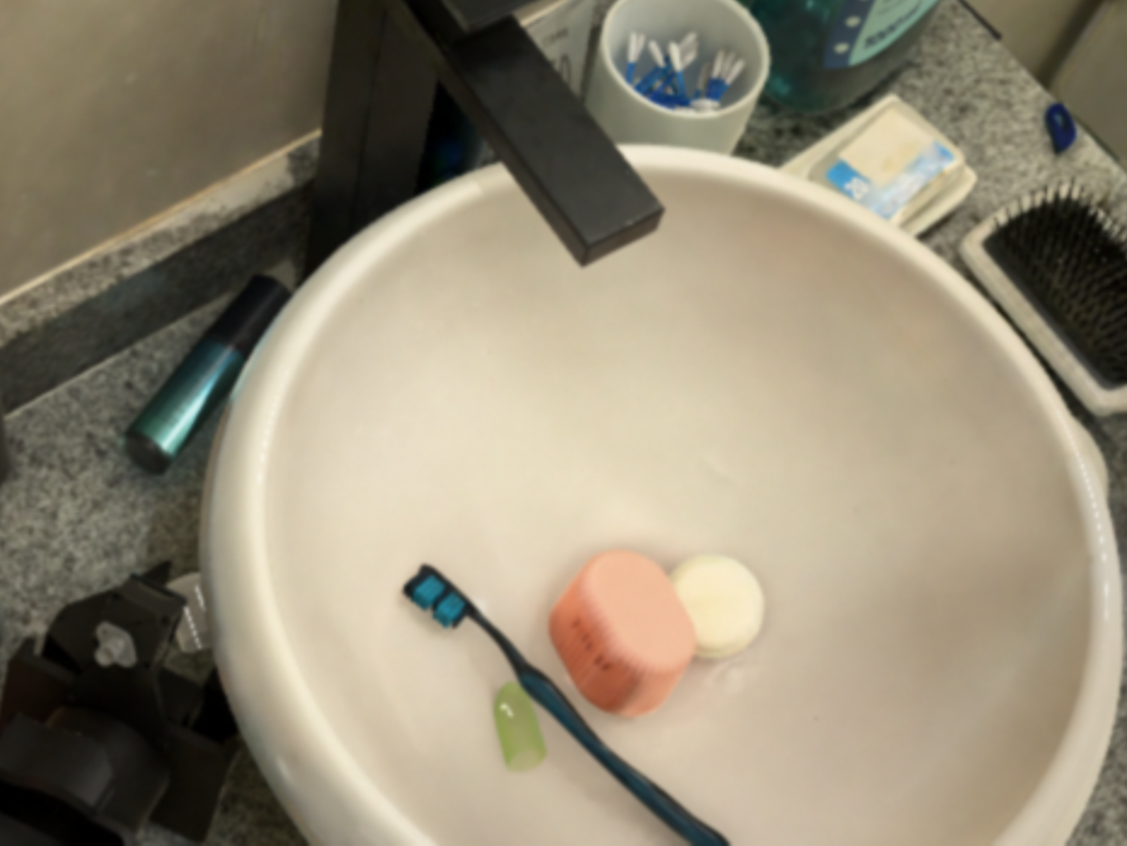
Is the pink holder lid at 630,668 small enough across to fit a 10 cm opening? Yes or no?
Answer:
yes
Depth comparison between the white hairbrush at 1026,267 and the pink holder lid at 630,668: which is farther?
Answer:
white hairbrush
